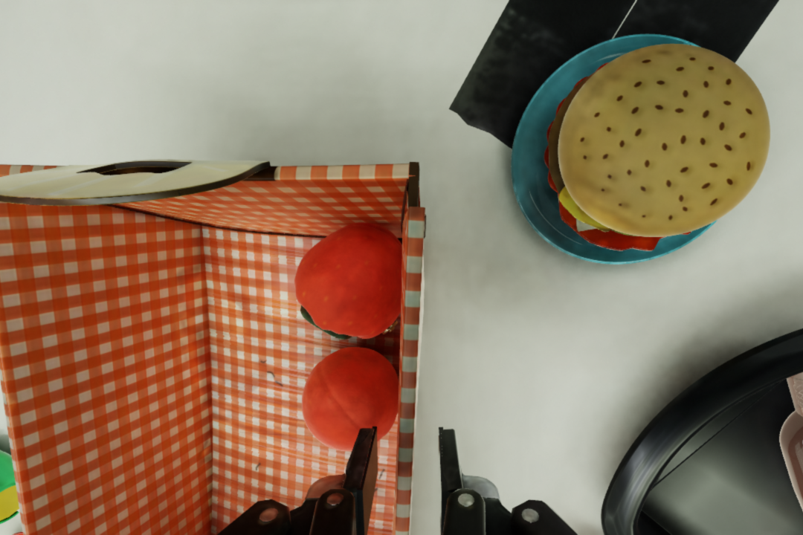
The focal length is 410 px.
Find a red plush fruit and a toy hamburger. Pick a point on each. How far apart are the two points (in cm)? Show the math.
Red plush fruit: at (365, 298), depth ~ 16.7 cm
Toy hamburger: at (652, 137), depth ~ 13.0 cm
Gap across the image ~ 11.0 cm
Depth gap = 16.7 - 13.0 = 3.7 cm
Straight-line distance = sqrt(gap across the image**2 + depth gap**2) = sqrt(11.0**2 + 3.7**2) = 11.6 cm
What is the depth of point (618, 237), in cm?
18.1
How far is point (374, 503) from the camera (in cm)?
24.9
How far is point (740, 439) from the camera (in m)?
0.202
